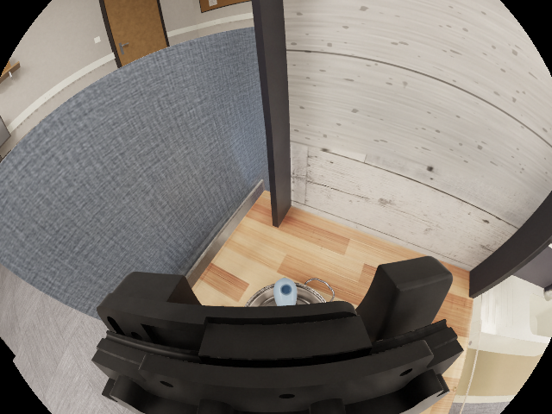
Looking through the camera, the blue handled scoop at (x=289, y=297) is about 20.1 cm away.
Pixel (x=78, y=317) lies at roughly 64.5 cm from the camera.
Of the two, pixel (x=284, y=285) and pixel (x=417, y=272), the farther is pixel (x=284, y=285).
The blue handled scoop at (x=289, y=297) lies at a distance from pixel (x=78, y=317) of about 124.4 cm.
Pixel (x=295, y=290) lies at roughly 20.7 cm from the camera.
Between pixel (x=71, y=312) and pixel (x=428, y=322), the one that lies farther from the camera is pixel (x=71, y=312).
